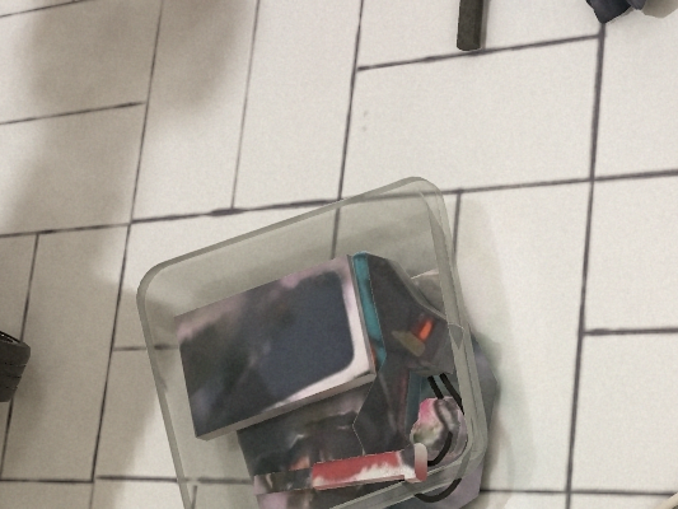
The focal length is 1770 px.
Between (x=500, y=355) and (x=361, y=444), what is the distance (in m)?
0.106

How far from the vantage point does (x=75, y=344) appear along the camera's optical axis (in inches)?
53.74

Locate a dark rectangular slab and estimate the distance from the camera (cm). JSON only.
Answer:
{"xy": [323, 355], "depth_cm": 117.9}

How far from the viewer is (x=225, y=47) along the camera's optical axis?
1357 millimetres

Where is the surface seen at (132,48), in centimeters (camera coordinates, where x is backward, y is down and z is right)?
(-141.6, -16.5, -16.5)

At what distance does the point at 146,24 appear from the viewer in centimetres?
141.4

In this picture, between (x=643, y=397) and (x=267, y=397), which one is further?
(x=267, y=397)

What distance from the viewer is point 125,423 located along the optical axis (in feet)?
4.308

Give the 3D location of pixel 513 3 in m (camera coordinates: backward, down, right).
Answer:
(-1.209, -0.172, 0.119)

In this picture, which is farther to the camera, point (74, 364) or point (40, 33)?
point (40, 33)

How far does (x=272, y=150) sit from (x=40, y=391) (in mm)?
269

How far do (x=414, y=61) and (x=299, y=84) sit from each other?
0.100 m

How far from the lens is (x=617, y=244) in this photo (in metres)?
1.111

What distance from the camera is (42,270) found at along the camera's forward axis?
1.409 metres

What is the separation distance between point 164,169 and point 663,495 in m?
0.497

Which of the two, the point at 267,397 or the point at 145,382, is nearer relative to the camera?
the point at 267,397

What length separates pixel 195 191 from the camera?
1.335 m

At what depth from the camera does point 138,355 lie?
1.324 metres
